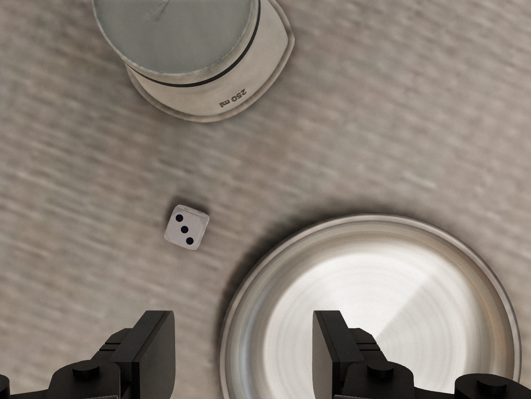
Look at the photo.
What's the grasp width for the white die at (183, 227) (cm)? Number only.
1.6
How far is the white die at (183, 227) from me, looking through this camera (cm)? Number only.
23.9
